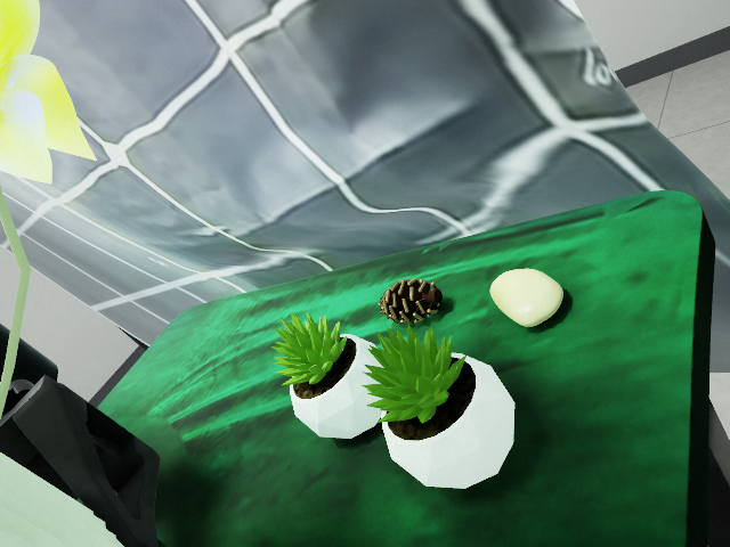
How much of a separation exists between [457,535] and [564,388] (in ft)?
0.281

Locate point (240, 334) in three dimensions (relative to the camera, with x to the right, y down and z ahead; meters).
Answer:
(-0.133, 0.065, 0.549)

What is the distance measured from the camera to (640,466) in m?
0.203

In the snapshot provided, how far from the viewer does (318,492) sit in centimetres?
30.0

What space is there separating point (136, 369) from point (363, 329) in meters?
0.407

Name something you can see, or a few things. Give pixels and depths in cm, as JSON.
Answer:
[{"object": "beige stone", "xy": [512, 293], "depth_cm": 30.2}, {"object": "small brown ornament", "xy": [407, 302], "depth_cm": 35.3}, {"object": "potted succulent", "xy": [456, 424], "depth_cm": 21.7}]

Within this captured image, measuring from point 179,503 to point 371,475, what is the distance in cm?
17.8

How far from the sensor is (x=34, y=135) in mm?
207

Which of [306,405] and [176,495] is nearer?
[306,405]

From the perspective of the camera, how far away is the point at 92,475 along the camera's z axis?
0.188 metres

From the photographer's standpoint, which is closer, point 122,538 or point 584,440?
point 122,538

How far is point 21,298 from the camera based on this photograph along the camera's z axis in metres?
0.159

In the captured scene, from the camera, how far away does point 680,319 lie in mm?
241

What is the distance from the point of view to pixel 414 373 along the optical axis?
224mm

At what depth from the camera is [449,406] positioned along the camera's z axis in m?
0.225

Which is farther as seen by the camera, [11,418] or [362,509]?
[362,509]

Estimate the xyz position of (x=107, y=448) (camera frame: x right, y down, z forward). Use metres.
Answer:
(-0.113, 0.077, 0.227)

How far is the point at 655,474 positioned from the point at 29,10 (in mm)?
299
